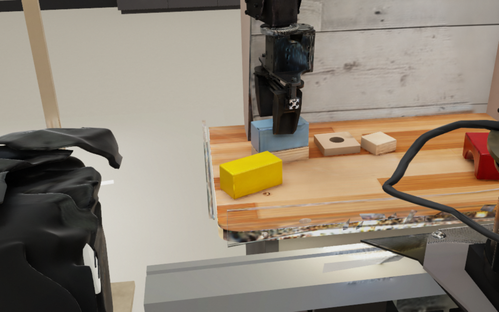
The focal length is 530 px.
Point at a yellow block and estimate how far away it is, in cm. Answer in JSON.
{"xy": [240, 183], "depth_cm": 52.0}
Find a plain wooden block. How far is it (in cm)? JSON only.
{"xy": [304, 152], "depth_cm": 60.0}
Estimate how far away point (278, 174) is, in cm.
54.4
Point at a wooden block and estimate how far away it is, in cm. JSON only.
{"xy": [336, 147], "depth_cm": 61.0}
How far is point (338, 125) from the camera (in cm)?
69.8
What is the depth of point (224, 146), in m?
0.646
